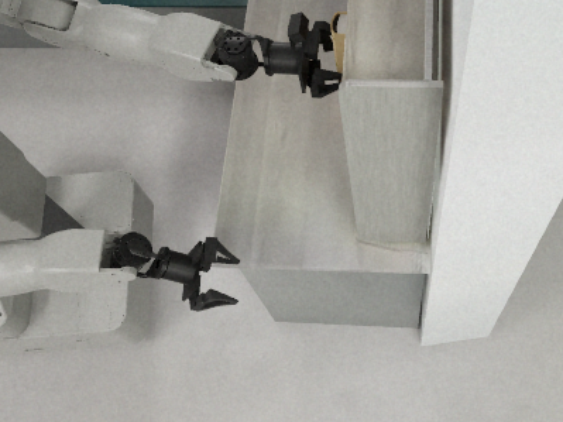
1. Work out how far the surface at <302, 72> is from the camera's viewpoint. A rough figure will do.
Approximately 1.2m.
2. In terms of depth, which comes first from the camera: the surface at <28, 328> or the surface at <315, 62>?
It's the surface at <315, 62>.
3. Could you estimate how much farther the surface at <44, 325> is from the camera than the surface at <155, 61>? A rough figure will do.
My estimate is 0.7m.
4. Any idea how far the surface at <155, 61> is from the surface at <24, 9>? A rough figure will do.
Around 0.3m.
